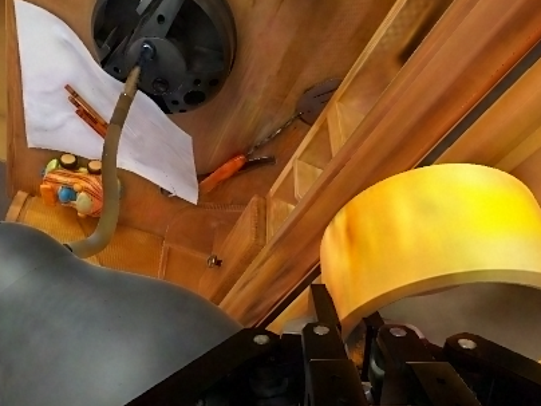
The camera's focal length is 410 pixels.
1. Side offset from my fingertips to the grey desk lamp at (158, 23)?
Left: 144mm
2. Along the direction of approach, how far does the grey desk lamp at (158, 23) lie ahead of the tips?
337mm
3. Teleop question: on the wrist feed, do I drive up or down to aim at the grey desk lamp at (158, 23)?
Up
